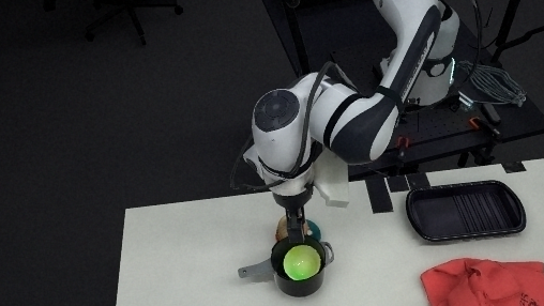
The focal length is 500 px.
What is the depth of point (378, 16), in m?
1.72
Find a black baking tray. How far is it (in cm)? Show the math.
Location: (497, 211)
Endpoints: (408, 217), (522, 204)
Apparent span = √((522 - 408)² + (217 - 204)²) = 115 px
True span ≈ 25.9 cm
Distance from the camera = focal length · true span / apparent span = 500 · 25.9 / 115 = 112.6 cm
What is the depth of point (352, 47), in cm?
161.0
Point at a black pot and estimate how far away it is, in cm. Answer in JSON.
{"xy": [284, 284], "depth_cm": 104.2}
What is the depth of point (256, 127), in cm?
73.9
